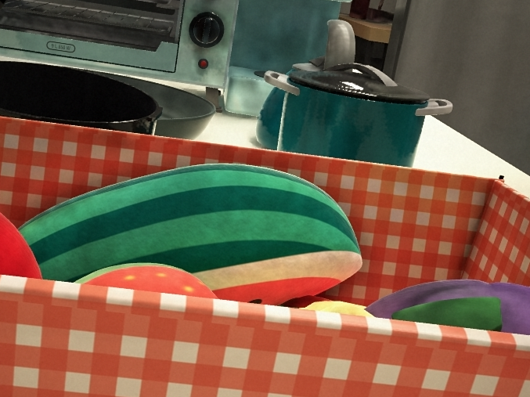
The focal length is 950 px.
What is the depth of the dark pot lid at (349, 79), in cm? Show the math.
Actual size ≈ 10.1 cm
Edges: (300, 71), (423, 91)
Size in pixels = √((423 - 300)² + (91 - 71)²) = 125 px
Depth = focal length × actual size / size in pixels = 950 × 10.1 / 125 = 76.8 cm
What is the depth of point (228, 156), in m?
0.360
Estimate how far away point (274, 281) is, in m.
0.322
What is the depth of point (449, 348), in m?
0.196
